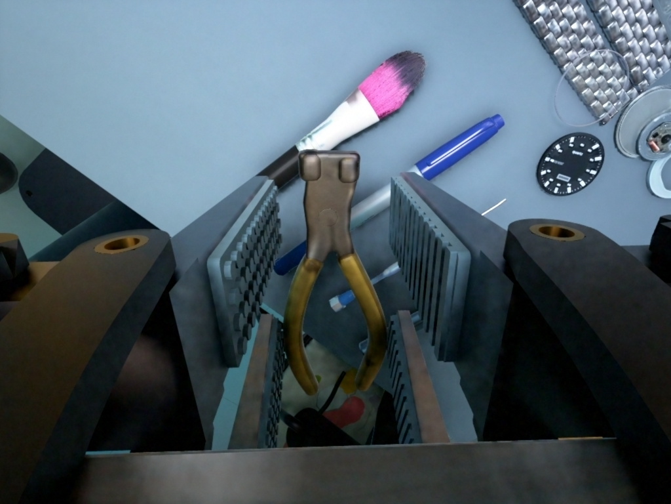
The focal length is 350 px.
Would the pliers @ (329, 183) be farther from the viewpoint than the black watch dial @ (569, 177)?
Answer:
No
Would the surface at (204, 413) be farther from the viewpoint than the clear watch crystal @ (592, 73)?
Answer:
No
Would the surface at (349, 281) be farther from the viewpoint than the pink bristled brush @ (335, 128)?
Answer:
No
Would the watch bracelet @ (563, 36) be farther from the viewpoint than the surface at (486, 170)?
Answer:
No
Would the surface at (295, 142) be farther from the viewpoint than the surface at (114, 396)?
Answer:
Yes
